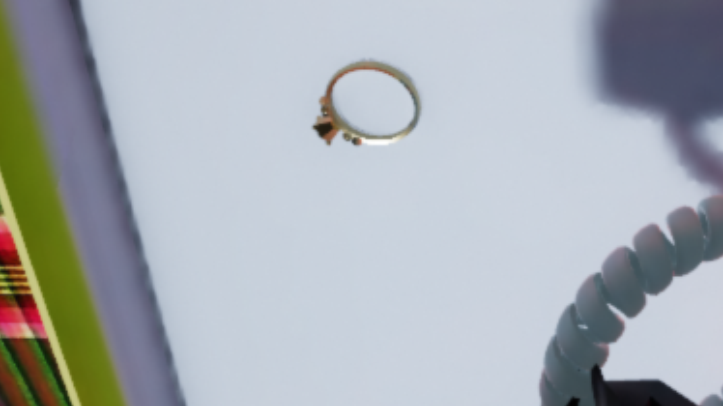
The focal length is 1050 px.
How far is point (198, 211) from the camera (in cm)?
23.8
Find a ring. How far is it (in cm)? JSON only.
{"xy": [327, 130], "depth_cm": 21.5}
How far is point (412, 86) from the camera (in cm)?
21.0
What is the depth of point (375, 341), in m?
0.257
